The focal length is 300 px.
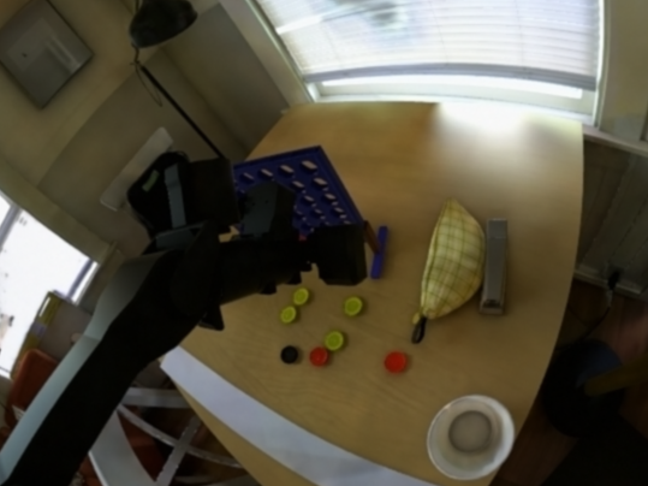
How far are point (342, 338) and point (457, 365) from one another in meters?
0.18

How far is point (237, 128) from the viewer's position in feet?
4.77

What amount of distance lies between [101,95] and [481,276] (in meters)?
1.52

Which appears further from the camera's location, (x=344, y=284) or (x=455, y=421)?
(x=455, y=421)

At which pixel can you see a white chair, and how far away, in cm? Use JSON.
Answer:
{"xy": [114, 456], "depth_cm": 36.1}

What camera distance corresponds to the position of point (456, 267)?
398 millimetres

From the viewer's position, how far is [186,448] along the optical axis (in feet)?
1.71

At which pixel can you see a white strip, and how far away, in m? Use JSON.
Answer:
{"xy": [272, 436], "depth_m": 0.413}

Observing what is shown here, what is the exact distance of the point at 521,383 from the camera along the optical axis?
30.9 centimetres

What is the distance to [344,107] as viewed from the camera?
2.725 ft

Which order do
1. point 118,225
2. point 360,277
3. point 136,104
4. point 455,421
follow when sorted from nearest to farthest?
point 360,277 < point 455,421 < point 136,104 < point 118,225

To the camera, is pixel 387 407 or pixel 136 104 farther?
pixel 136 104

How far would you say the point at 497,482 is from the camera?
2.215 feet

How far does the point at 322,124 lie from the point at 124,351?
80.5 centimetres

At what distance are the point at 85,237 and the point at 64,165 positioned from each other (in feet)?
1.19

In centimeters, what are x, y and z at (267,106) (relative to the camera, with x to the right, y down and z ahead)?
(-23.7, -57.8, 116.1)

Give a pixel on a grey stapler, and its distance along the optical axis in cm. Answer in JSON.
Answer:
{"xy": [495, 286], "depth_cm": 35.7}

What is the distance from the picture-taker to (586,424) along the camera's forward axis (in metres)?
0.60

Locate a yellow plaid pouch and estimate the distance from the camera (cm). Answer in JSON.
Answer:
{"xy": [458, 241], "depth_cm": 41.5}

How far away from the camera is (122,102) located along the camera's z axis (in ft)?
3.46

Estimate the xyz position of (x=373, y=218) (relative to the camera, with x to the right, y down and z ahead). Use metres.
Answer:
(0.094, -0.047, 0.567)
